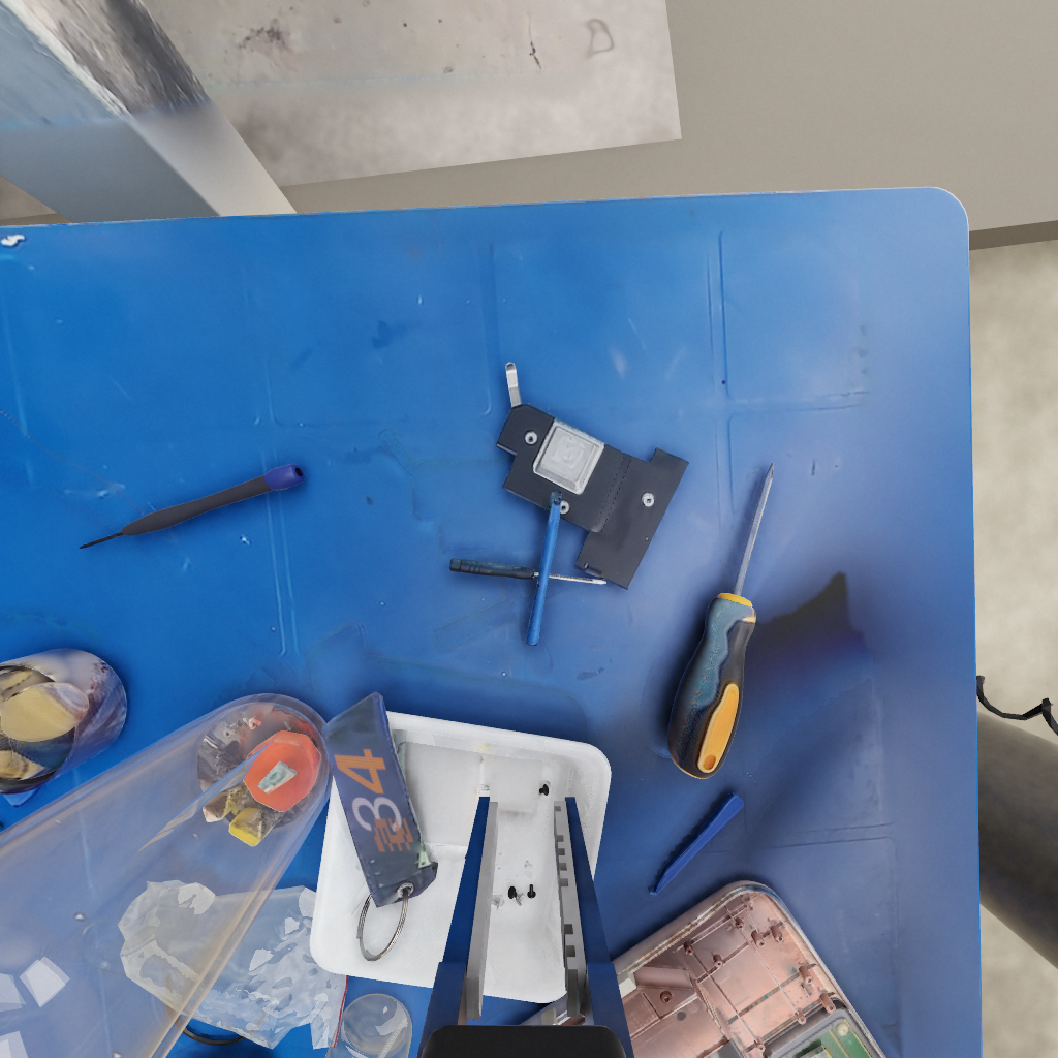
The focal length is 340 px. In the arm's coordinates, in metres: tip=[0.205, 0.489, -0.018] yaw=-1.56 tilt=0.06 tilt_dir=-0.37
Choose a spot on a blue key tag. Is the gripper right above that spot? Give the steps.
Blue key tag: at (385, 790)
Where the gripper would land: (525, 734)
Gap right in the picture ≈ -0.066 m
Gap up in the picture ≈ -0.026 m
Picture right, in the arm's axes = (cos(yaw), sin(yaw)) = (cos(-1.56), sin(-1.56)) = (0.011, -1.000)
Picture up, in the arm's axes = (-sin(yaw), cos(yaw)) = (1.000, 0.011)
Move = gap right × picture right + gap up × picture up = -0.066 × (0.011, -1.000) + (-0.026) × (1.000, 0.011) = (-0.027, 0.066) m
Target = tip + move = (0.205, 0.489) + (-0.027, 0.066) = (0.178, 0.555) m
Distance to move = √((-0.027)² + 0.066²) = 0.071 m
Lined up (within 0.02 m)? 0.071 ≥ 0.02, so no
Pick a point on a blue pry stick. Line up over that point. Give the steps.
Blue pry stick: at (534, 627)
Where the gripper would land: (525, 734)
Gap right in the picture ≈ 0.005 m
Gap up in the picture ≈ 0.048 m
Picture right, in the arm's axes = (cos(yaw), sin(yaw)) = (cos(-1.56), sin(-1.56)) = (0.011, -1.000)
Picture up, in the arm's axes = (-sin(yaw), cos(yaw)) = (1.000, 0.011)
Move = gap right × picture right + gap up × picture up = 0.005 × (0.011, -1.000) + 0.048 × (1.000, 0.011) = (0.048, -0.004) m
Target = tip + move = (0.205, 0.489) + (0.048, -0.004) = (0.253, 0.485) m
Distance to move = √(0.048² + (-0.004)²) = 0.048 m
Already lined up (within 0.02 m)? 0.048 ≥ 0.02, so no
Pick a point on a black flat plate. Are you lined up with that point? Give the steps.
Black flat plate: at (626, 518)
Where the gripper would land: (525, 734)
Gap right in the picture ≈ 0.052 m
Gap up in the picture ≈ 0.103 m
Picture right, in the arm's axes = (cos(yaw), sin(yaw)) = (cos(-1.56), sin(-1.56)) = (0.011, -1.000)
Picture up, in the arm's axes = (-sin(yaw), cos(yaw)) = (1.000, 0.011)
Move = gap right × picture right + gap up × picture up = 0.052 × (0.011, -1.000) + 0.103 × (1.000, 0.011) = (0.104, -0.051) m
Target = tip + move = (0.205, 0.489) + (0.104, -0.051) = (0.309, 0.438) m
Distance to move = √(0.104² + (-0.051)²) = 0.116 m
Lined up (within 0.02 m)? 0.116 ≥ 0.02, so no
